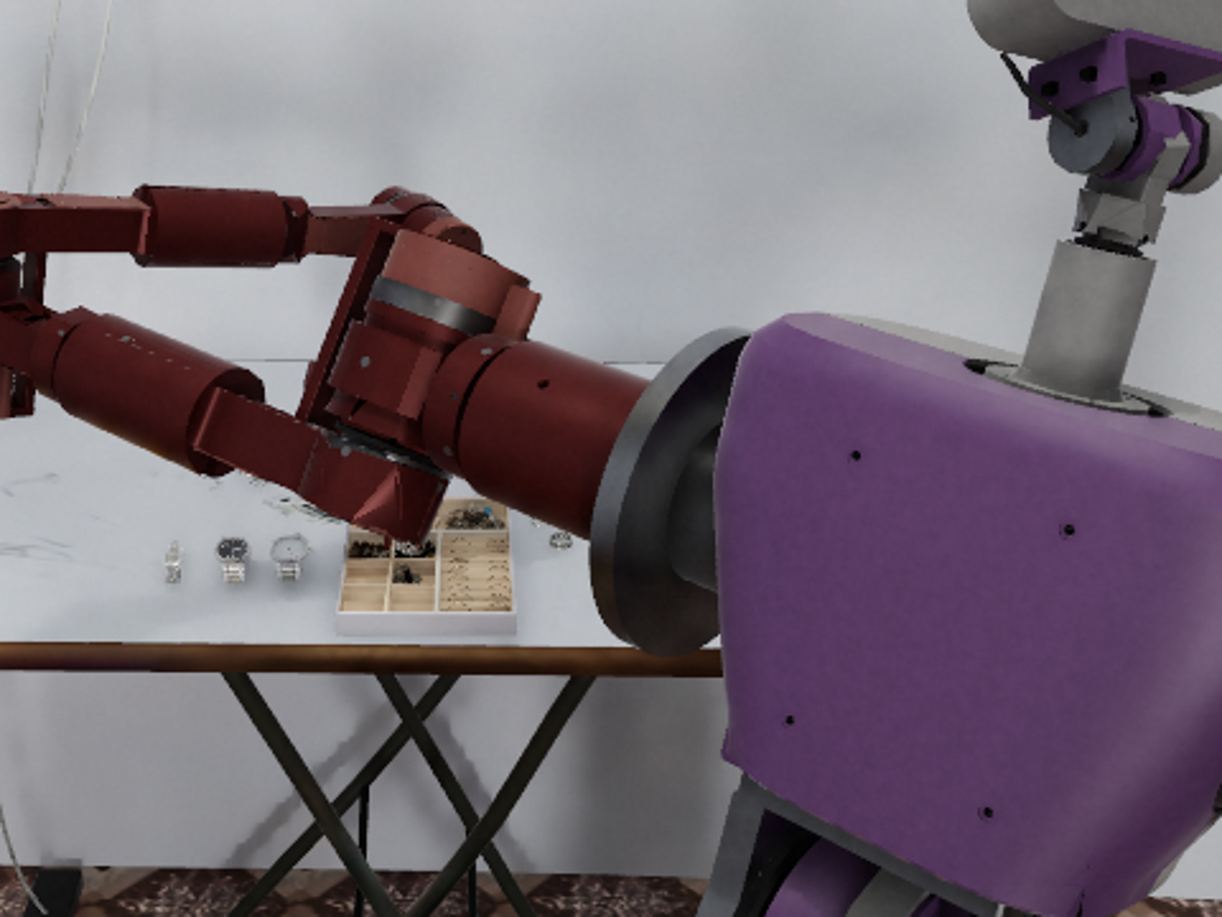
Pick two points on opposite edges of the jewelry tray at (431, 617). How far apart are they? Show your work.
True span ≈ 15.6 cm
Edge pixels: (341, 566), (513, 566)
Span in pixels = 513 - 341 = 172 px
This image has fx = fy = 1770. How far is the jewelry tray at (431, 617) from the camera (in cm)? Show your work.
Depth = focal length · true span / span in pixels = 1770 · 15.6 / 172 = 160.5 cm
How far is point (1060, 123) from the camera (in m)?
0.76
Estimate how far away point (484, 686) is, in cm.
226.1
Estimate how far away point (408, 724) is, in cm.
209.6
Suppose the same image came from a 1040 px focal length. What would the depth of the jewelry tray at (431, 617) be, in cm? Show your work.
Depth = focal length · true span / span in pixels = 1040 · 15.6 / 172 = 94.3 cm
